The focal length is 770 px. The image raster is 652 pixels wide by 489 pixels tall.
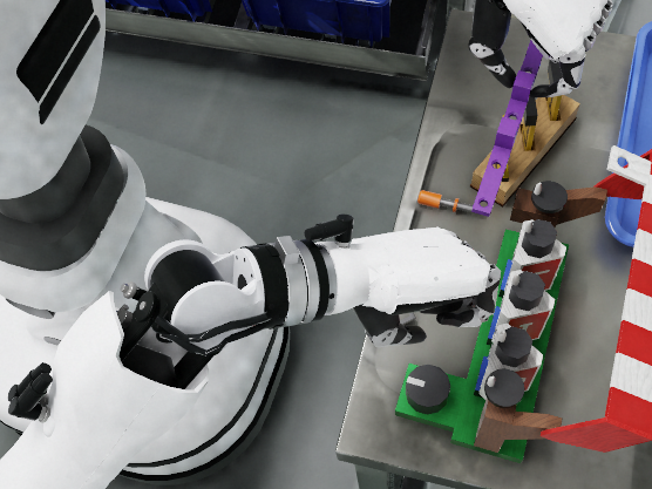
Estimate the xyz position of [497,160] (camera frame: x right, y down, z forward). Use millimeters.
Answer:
(153, -75, 684)

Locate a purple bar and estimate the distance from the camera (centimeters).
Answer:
(520, 87), 69.8 centimeters

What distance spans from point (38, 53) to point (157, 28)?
1254mm

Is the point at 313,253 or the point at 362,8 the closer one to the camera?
the point at 313,253

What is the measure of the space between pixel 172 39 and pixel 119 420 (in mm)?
1553

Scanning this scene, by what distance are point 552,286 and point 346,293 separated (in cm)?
35.1

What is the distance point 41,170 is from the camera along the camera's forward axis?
0.806 m

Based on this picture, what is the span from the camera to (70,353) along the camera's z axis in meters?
0.497

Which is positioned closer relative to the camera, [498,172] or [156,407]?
[156,407]

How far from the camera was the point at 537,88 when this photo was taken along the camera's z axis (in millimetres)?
696

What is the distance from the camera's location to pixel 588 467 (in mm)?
729

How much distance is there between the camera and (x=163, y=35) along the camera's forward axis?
191.3cm

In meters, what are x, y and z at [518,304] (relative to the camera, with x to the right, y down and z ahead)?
(0.173, 0.054, 0.684)

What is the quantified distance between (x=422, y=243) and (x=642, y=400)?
0.201m

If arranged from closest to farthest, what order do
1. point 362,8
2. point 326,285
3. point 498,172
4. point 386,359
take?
point 326,285 < point 498,172 < point 386,359 < point 362,8

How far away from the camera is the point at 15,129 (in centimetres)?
69.8

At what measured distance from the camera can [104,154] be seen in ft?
3.335

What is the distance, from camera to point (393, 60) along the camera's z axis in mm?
1751
